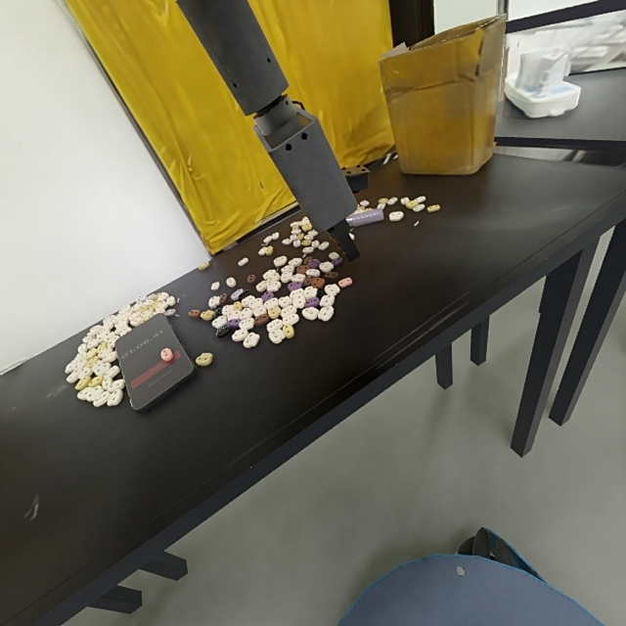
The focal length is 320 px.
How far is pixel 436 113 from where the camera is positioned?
0.49m

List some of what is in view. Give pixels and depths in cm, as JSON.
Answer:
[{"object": "black smartphone", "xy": [140, 368], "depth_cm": 39.1}, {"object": "yellow cardboard box", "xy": [424, 99], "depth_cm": 48.4}]

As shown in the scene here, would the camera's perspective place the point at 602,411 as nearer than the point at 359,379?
No

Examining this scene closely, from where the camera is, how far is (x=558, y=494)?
2.570ft

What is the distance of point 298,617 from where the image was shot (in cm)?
76.0

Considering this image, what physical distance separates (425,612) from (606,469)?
2.001 ft

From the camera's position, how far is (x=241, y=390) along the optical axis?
0.33m

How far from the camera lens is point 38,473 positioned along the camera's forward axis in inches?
12.97

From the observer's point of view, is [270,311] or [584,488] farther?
[584,488]

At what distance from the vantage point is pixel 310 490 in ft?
3.15

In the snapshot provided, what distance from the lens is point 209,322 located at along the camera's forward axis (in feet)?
1.42

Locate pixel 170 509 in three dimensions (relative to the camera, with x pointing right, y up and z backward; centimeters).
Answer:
(-11.5, -15.8, -26.1)

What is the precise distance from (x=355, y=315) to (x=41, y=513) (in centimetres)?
35.1

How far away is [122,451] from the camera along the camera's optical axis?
318mm

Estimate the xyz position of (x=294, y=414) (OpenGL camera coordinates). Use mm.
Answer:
(-16, -91, -291)

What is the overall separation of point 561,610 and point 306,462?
671mm

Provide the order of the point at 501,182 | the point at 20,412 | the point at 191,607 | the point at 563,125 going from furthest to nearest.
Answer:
the point at 191,607, the point at 563,125, the point at 501,182, the point at 20,412

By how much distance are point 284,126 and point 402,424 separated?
0.95 meters
